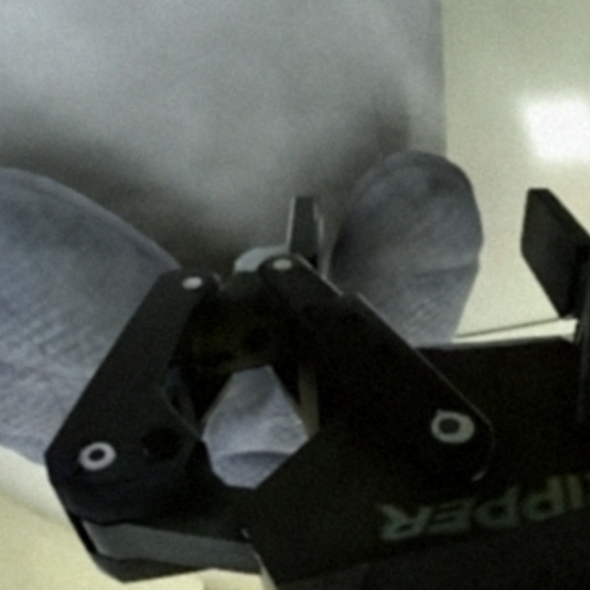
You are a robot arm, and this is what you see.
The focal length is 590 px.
Next: the spot at [564, 412] or the spot at [310, 275], which is closer to the camera?
The spot at [564, 412]

From the camera's point of view, which is nearer: the spot at [72, 185] or the spot at [177, 463]?
The spot at [177, 463]

From where this photo was taken, how far away is the spot at [106, 412]?
86 mm

Can you tell how much farther the camera is from the spot at [451, 307] than from the spot at [8, 138]?
23 mm

What is the Euclidean distance between the spot at [72, 185] and the spot at [8, 138]?
24 mm

Next, the distance between the spot at [310, 275] and the spot at [451, 307].
68 mm

